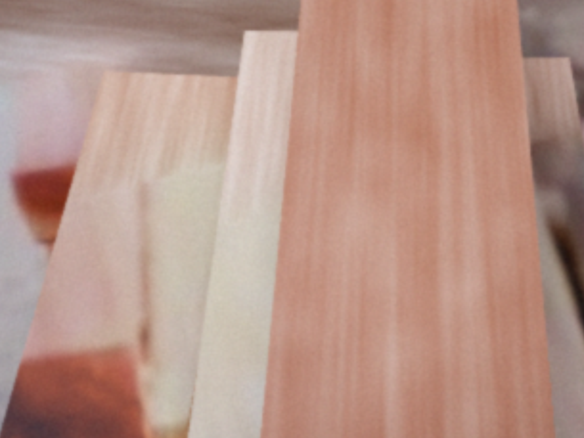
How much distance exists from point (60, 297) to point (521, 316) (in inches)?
7.39

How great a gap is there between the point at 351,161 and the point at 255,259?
6.3 centimetres

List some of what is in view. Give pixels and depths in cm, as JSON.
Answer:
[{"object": "reddish plank", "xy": [439, 238], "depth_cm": 10.3}]

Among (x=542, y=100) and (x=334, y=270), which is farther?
(x=542, y=100)

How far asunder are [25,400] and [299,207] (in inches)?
5.82

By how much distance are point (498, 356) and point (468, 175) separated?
0.051m

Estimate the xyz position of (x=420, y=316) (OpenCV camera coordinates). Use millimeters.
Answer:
(34, 26, 98)

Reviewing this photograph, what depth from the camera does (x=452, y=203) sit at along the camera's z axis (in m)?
0.105

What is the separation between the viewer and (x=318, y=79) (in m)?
0.129

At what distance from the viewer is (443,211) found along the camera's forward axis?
4.13 inches

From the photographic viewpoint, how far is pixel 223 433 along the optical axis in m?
0.145

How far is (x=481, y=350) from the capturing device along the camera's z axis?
91 mm

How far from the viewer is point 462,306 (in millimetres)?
96

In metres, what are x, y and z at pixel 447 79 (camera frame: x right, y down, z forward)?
(0.049, -0.044, 0.118)

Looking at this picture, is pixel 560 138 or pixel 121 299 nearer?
pixel 560 138

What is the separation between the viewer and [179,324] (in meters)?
0.184

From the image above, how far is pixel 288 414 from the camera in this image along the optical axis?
10.0cm

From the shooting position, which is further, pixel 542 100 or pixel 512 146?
pixel 542 100
